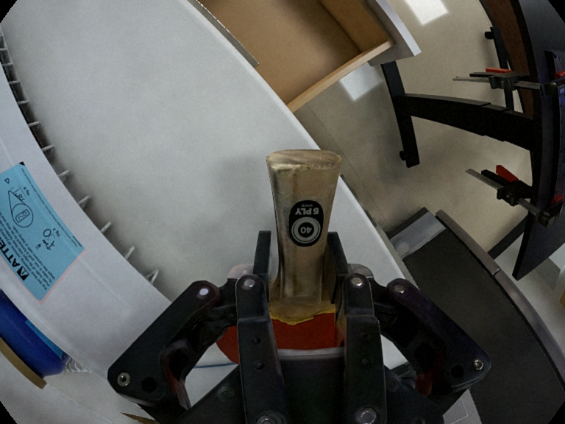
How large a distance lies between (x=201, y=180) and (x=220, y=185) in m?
0.016

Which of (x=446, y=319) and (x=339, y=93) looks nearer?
(x=446, y=319)

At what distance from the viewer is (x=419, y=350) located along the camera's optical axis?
3.04 inches

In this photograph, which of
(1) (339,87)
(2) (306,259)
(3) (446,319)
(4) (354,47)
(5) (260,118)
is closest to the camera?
(3) (446,319)

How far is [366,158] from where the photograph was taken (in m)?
1.031

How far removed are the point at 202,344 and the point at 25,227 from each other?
152 millimetres

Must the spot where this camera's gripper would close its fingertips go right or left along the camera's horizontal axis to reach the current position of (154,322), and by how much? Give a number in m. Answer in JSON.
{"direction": "left", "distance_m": 0.056}

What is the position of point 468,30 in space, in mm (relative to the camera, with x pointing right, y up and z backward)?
(965, 942, -671)

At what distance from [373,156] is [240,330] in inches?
43.17

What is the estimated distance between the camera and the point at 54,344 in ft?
0.572

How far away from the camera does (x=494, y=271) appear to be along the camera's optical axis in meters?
0.591

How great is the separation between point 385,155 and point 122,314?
1130 mm

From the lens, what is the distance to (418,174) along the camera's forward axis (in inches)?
41.88

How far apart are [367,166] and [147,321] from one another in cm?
107.5

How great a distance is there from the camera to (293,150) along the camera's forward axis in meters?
0.109

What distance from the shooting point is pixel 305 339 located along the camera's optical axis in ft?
0.579

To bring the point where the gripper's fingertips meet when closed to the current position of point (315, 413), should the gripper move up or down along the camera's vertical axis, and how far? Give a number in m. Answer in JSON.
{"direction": "down", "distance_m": 0.037}

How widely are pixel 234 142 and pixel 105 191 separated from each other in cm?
13.7

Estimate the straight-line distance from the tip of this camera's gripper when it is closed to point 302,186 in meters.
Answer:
0.052

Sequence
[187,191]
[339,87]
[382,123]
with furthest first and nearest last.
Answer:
[382,123] > [339,87] > [187,191]

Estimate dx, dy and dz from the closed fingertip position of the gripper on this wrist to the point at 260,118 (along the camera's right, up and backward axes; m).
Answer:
(-0.025, 0.085, -0.016)

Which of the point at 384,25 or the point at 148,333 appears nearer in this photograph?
the point at 148,333

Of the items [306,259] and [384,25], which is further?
[384,25]

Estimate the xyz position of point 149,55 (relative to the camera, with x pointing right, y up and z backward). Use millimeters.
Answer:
(-99, 116, -127)

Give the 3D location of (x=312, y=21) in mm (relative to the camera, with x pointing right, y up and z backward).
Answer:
(66, 419, -394)

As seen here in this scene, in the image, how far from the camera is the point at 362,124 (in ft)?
3.136

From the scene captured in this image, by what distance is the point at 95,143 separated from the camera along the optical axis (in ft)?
0.510
